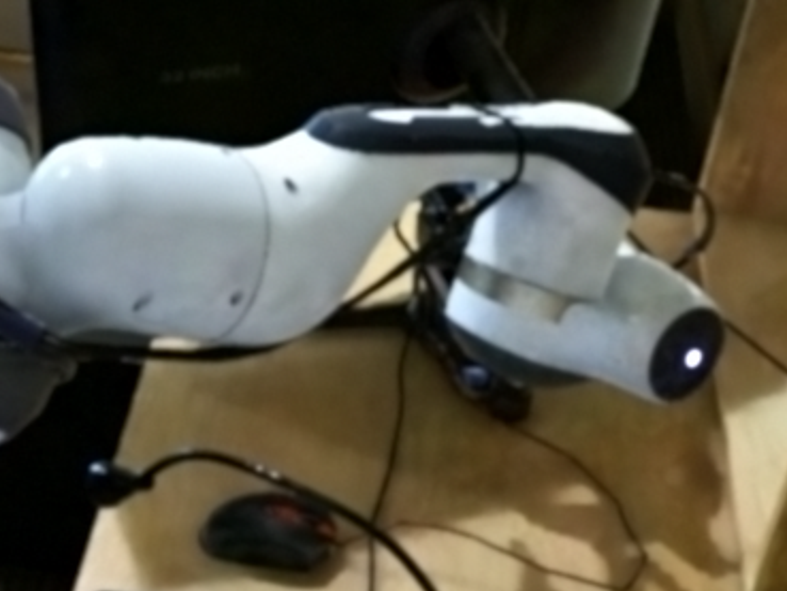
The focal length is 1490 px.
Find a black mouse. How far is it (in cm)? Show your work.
Location: (235, 530)
Endpoints: (205, 521), (334, 538)
Size in the image = √((334 - 205)² + (538 - 521)²) = 130 px
Physical size ≈ 11.5 cm
Depth = focal length × physical size / size in the image = 1490 × 11.5 / 130 = 131.8 cm
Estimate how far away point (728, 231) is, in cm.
172.1
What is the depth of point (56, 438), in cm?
206.2
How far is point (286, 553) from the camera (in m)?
1.28
